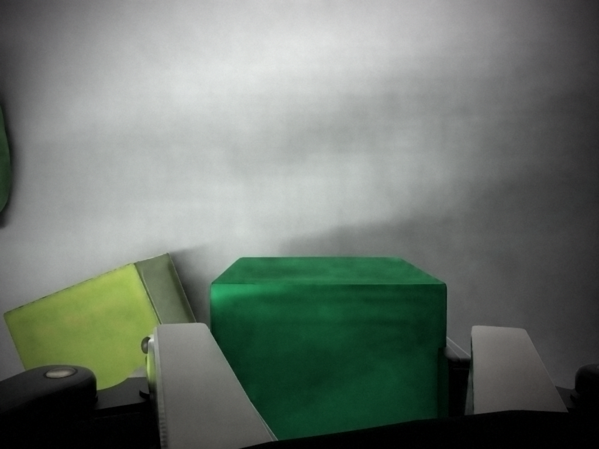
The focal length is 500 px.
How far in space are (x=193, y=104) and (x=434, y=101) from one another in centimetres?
11.7

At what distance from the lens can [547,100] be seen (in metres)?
0.243

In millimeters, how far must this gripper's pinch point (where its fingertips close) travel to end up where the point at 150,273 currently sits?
95

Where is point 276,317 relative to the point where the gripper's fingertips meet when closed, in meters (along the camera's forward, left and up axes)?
(-0.031, 0.012, 0.017)

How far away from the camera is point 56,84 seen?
244 millimetres

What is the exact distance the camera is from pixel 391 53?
0.243 m

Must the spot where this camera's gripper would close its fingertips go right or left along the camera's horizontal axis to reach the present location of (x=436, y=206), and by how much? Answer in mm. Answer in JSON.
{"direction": "right", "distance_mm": 60}

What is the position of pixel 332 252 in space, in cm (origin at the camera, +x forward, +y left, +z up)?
(24.5, -1.6, -1.4)

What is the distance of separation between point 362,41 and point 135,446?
208 mm

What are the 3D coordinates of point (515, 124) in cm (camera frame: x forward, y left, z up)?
(24.3, -10.5, 4.8)

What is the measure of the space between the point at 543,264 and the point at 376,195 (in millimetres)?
88

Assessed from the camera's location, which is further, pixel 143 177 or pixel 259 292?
pixel 143 177

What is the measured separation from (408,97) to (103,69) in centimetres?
14.8

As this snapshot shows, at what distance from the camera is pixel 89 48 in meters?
0.243

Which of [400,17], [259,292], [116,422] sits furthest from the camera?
[400,17]

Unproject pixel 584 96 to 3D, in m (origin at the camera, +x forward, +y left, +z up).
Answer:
(0.243, -0.138, 0.062)

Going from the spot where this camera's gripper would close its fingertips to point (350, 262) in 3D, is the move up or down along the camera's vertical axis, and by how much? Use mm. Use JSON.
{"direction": "up", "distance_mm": 27}

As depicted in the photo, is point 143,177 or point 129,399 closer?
point 129,399

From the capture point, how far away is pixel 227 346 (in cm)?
11.5

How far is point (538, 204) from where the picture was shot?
24.4 cm

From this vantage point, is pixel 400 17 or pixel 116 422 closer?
pixel 116 422

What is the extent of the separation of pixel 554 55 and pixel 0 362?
1.013 feet

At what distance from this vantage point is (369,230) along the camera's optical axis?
0.245 meters

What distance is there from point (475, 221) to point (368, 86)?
0.084 meters

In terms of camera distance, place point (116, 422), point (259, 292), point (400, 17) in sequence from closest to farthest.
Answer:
point (116, 422) < point (259, 292) < point (400, 17)

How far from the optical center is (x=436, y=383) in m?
0.115

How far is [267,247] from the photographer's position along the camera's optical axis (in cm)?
24.5
